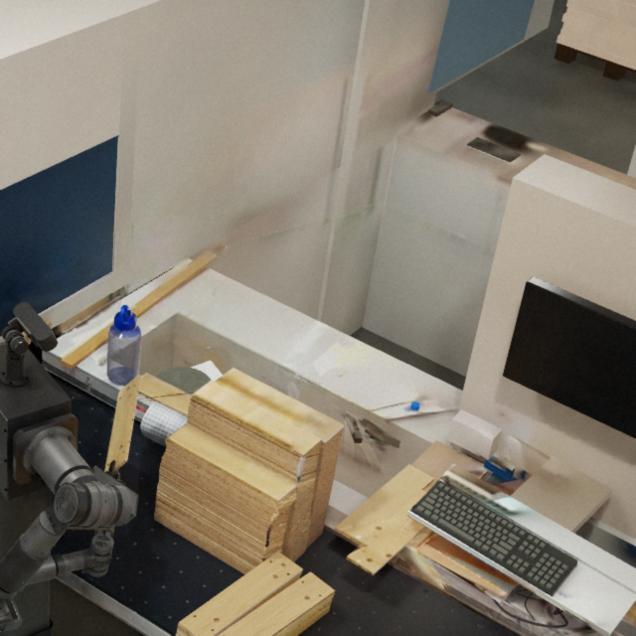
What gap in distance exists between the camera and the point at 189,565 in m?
3.690

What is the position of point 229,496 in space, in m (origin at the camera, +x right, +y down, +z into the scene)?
(-0.242, 0.485, 3.600)

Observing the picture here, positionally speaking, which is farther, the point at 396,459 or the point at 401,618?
the point at 396,459

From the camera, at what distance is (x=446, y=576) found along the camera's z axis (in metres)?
3.668

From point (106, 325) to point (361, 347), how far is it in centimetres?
85.6

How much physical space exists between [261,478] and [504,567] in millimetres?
686

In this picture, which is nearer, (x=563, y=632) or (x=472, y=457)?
(x=563, y=632)

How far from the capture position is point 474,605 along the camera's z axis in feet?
11.981

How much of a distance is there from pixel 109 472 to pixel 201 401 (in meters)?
0.325

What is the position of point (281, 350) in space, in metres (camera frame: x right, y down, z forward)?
(-0.121, 0.108, 4.413)

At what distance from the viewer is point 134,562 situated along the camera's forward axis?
3673mm

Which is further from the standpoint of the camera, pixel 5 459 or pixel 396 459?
pixel 396 459

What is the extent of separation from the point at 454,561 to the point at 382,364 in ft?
3.110

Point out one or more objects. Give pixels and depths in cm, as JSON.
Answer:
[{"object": "keyboard", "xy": [494, 531], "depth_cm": 356.1}, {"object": "wood board", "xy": [127, 405], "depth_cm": 378.0}, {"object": "blue water bottle", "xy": [128, 342], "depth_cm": 404.7}]

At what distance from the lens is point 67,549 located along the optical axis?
368.5 centimetres

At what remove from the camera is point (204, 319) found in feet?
14.781

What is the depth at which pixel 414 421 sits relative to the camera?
4182 millimetres

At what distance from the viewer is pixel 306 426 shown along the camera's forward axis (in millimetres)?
3624
